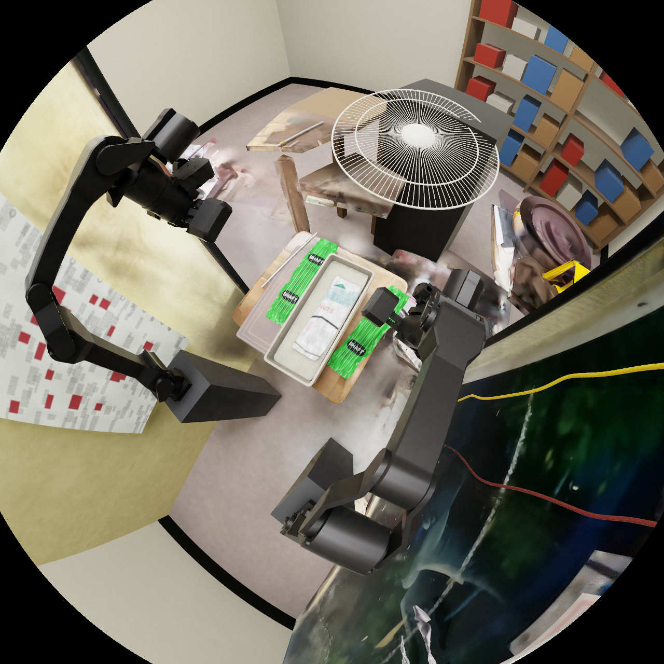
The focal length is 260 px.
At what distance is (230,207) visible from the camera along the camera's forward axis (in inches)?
12.80

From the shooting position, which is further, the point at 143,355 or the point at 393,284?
the point at 393,284

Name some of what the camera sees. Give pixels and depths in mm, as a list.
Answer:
- white printed packet [324,319]: 532 mm
- grey plastic box [307,292]: 540 mm
- translucent plastic lid [257,332]: 592 mm
- crumpled white packaging [502,224]: 458 mm

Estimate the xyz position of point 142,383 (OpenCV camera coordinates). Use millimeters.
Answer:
(-386, 104, 425)

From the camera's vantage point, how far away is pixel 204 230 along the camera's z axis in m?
0.306

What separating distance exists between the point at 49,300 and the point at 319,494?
1.999ft

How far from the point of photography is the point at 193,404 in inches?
22.74

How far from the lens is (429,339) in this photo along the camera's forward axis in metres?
0.264

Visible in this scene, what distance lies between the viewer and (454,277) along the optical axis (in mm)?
341

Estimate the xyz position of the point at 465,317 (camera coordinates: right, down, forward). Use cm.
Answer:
(15.1, -1.7, 26.7)

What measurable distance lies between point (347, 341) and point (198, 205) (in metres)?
0.413

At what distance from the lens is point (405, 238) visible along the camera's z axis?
4.003 feet

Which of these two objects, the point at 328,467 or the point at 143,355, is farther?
the point at 328,467

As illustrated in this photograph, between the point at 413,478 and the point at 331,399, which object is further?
the point at 331,399

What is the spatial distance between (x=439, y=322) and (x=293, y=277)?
0.431 metres

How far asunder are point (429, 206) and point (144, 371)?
1099 mm

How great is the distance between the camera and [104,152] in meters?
0.151

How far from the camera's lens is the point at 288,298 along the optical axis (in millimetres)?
601
